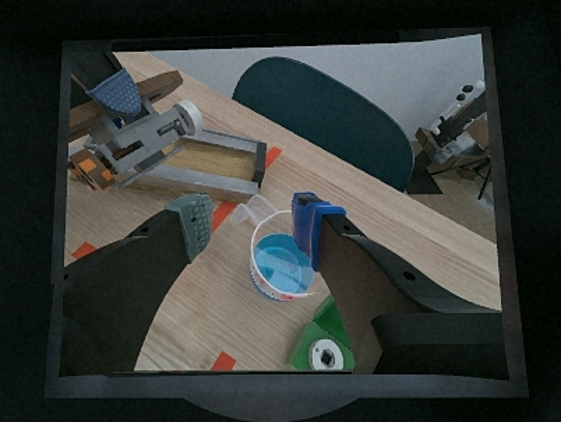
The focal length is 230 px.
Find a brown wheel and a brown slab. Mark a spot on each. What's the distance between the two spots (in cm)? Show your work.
Brown wheel: at (96, 165), depth ~ 16.2 cm
Brown slab: at (148, 90), depth ~ 19.1 cm
Offset across the image ~ 6.8 cm
Depth offset = 19.1 - 16.2 = 2.9 cm
Total distance = sqrt(offset across the image**2 + depth offset**2) = sqrt(6.8**2 + 2.9**2) = 7.4 cm
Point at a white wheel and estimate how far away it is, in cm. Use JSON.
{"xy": [193, 116], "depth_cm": 21.1}
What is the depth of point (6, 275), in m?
0.014
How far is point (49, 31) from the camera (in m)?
0.017
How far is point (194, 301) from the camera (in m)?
0.272
